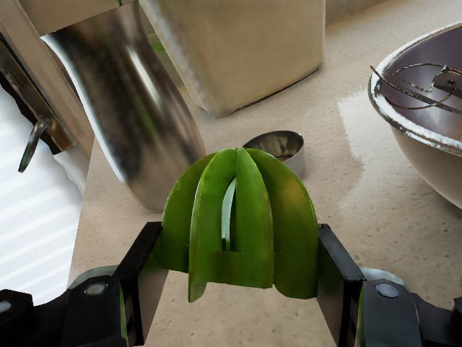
move to the tall silver pitcher in tool frame ... 3 inches left / 2 inches up / 5 inches forward
